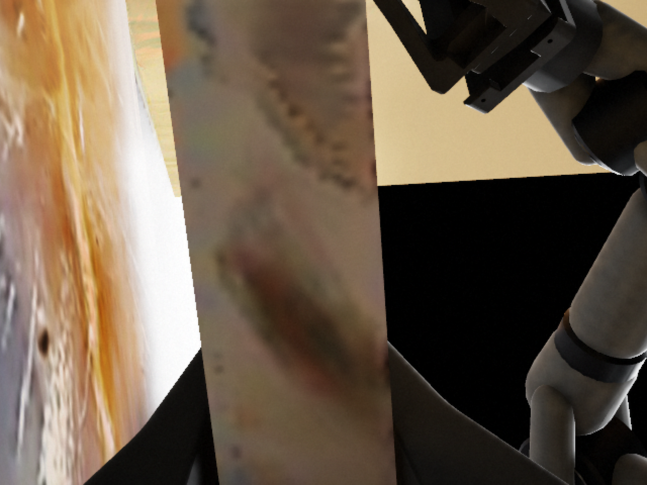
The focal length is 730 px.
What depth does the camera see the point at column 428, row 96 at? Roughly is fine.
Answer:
1.35 meters
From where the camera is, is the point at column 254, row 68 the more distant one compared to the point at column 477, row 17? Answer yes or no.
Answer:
No
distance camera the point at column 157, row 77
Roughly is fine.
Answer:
1.29 meters
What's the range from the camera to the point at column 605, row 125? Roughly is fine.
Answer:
0.42 meters
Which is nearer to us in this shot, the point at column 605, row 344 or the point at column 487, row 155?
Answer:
The point at column 605, row 344
